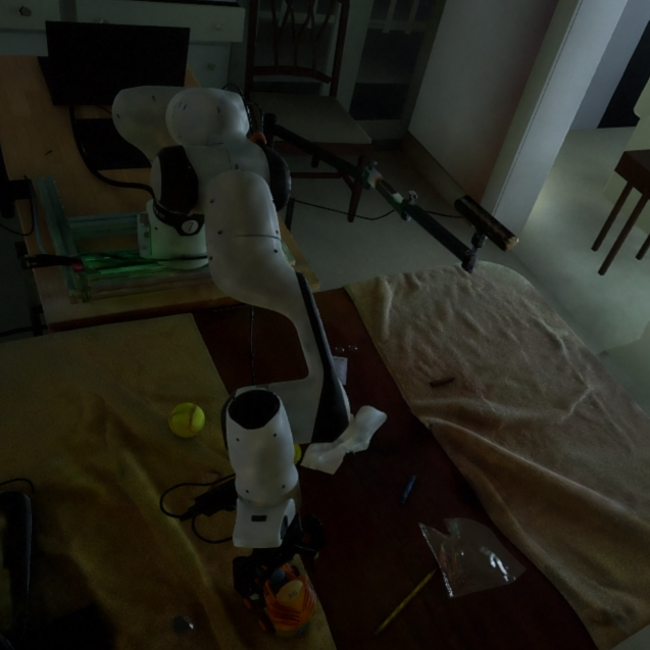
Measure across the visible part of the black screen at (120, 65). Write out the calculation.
Physical size ≈ 45.7 cm
Edges: (38, 62), (185, 69)
Apparent size = √((185 - 38)² + (69 - 62)²) = 147 px
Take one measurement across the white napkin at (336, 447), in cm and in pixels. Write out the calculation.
Physical size ≈ 18.4 cm
Edges: (310, 468), (383, 412)
Apparent size = √((383 - 310)² + (468 - 412)²) = 92 px
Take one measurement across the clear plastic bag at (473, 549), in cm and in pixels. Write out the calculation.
Physical size ≈ 14.6 cm
Edges: (460, 517), (489, 588)
Apparent size = √((489 - 460)² + (588 - 517)²) = 77 px
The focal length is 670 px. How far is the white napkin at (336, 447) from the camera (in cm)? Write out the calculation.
Depth = focal length × physical size / apparent size = 670 × 18.4 / 92 = 134.0 cm
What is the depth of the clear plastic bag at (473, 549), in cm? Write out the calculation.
Depth = focal length × physical size / apparent size = 670 × 14.6 / 77 = 127.0 cm
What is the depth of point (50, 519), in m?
1.083
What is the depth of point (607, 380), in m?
1.673
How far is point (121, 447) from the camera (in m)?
1.208
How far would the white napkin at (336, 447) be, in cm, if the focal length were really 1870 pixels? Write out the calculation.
Depth = focal length × physical size / apparent size = 1870 × 18.4 / 92 = 374.0 cm
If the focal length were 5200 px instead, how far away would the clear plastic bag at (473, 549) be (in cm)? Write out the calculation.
Depth = focal length × physical size / apparent size = 5200 × 14.6 / 77 = 986.0 cm
